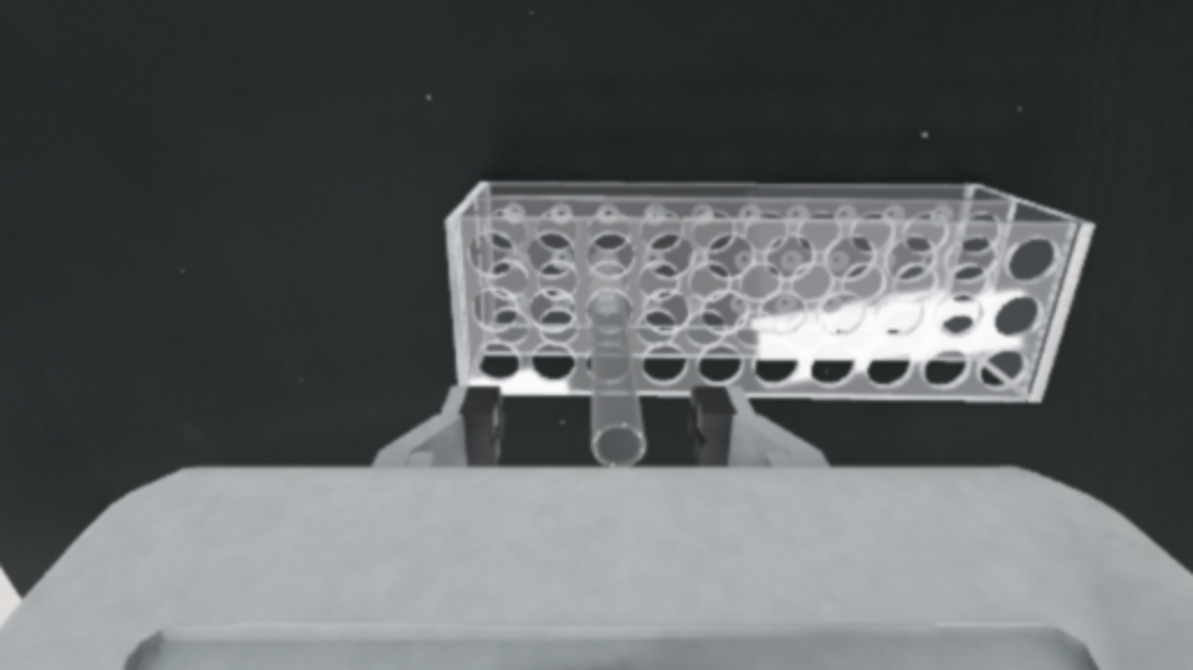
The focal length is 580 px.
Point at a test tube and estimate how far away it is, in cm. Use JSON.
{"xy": [612, 424], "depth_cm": 16.5}
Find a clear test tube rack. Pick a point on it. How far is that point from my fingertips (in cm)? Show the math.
Where the fingertips would meet: pixel (596, 406), depth ≈ 17.9 cm
Clear test tube rack: pixel (777, 261), depth ≈ 27.0 cm
Forward = object depth - fingertip depth = 27.0 - 17.9 = 9.1 cm
Right of the fingertips ≈ 8.7 cm
Down from the fingertips ≈ -4.2 cm
Distance = sqrt(forward^2 + right^2 + down^2) = sqrt(9.1^2 + 8.7^2 + (-4.2)^2) = 13.3 cm
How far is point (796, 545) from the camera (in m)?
0.105
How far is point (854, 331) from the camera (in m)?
0.243
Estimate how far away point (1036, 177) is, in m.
0.292
